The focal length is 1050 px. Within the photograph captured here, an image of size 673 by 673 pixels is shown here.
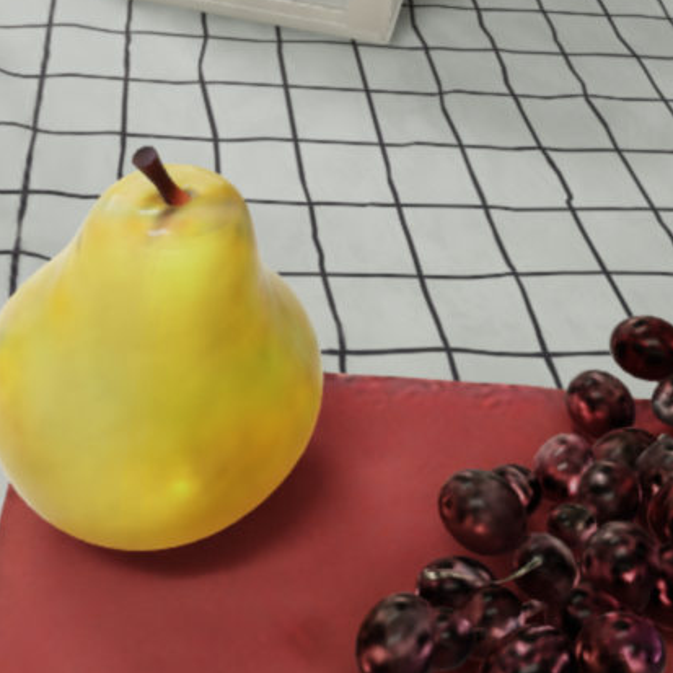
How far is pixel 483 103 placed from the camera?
1.704 ft

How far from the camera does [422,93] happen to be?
52.1 cm

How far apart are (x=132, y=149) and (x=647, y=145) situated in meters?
0.241

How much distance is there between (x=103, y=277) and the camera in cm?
18.9

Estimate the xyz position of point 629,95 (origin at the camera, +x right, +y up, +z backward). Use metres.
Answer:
(0.150, 0.123, -0.541)

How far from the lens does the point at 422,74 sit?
53.6 centimetres

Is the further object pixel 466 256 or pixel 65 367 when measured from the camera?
pixel 466 256

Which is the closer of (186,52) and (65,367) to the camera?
(65,367)

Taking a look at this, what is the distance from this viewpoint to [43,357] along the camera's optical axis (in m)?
0.205

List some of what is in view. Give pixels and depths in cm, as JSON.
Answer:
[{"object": "yellow pear", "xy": [118, 346], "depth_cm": 19.5}]

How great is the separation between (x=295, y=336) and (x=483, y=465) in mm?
77

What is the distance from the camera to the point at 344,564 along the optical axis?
246 mm

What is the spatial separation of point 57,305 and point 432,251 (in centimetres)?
24.1

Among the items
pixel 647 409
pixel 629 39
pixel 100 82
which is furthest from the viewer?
pixel 629 39

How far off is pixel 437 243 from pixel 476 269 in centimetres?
2.1

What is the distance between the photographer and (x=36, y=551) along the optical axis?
242 millimetres

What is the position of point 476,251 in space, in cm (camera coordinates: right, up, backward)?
(5.7, 3.4, -42.7)

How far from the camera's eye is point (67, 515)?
21.2cm
